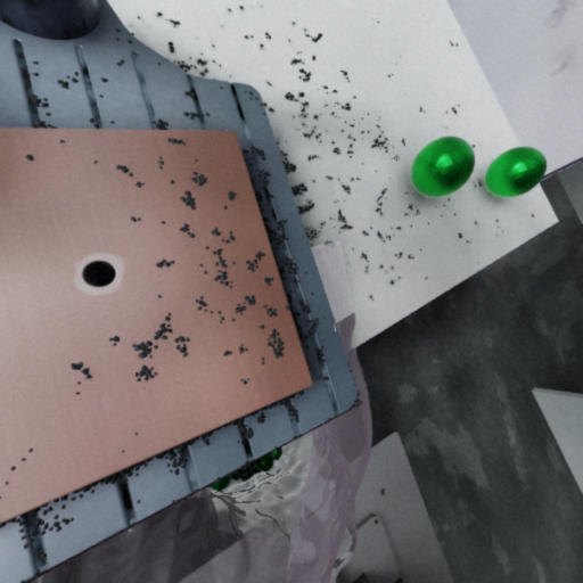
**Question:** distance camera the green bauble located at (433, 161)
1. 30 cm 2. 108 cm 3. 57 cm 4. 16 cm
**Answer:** 4

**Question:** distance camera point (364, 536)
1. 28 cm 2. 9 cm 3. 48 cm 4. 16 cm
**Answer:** 3

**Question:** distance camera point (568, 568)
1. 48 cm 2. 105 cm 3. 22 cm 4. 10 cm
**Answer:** 2

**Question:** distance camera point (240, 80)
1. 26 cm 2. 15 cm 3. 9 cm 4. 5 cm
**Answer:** 2

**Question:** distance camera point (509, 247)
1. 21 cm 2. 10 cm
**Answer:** 1

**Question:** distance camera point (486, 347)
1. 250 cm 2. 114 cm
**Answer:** 2

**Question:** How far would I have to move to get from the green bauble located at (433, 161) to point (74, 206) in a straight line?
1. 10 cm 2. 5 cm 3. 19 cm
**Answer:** 3

